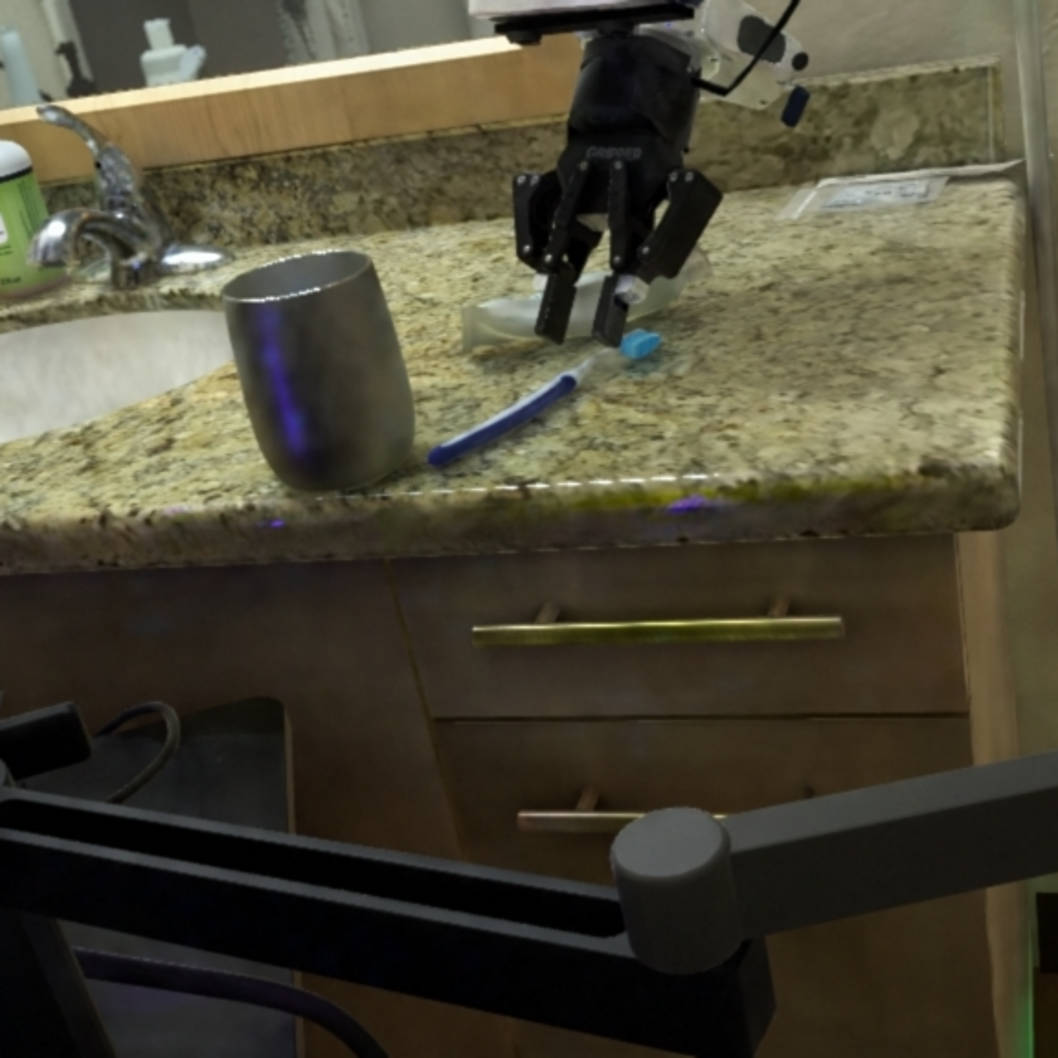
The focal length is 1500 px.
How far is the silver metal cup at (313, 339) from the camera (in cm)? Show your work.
Physical size ≈ 13.2 cm
Endpoints: (293, 257), (351, 488)
Size in pixels = √((351 − 293)² + (488 − 257)²) = 238 px
Distance from the camera = focal length × physical size / size in pixels = 1500 × 13.2 / 238 = 83.2 cm
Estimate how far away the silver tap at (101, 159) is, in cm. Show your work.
Physical size ≈ 9.4 cm
Endpoints: (66, 108), (131, 203)
Size in pixels = √((131 − 66)² + (203 − 108)²) = 115 px
Distance from the camera = focal length × physical size / size in pixels = 1500 × 9.4 / 115 = 122.6 cm
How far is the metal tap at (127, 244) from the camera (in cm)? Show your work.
Physical size ≈ 6.5 cm
Endpoints: (123, 207), (133, 284)
Size in pixels = √((133 − 123)² + (284 − 207)²) = 78 px
Distance from the camera = focal length × physical size / size in pixels = 1500 × 6.5 / 78 = 125.0 cm
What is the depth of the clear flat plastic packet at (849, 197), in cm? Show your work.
Physical size ≈ 11.9 cm
Endpoints: (786, 206), (944, 186)
Size in pixels = √((944 − 786)² + (206 − 186)²) = 159 px
Distance from the camera = focal length × physical size / size in pixels = 1500 × 11.9 / 159 = 112.3 cm
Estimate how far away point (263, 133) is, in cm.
128.9
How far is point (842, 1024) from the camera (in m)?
0.904
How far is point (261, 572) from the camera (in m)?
0.848
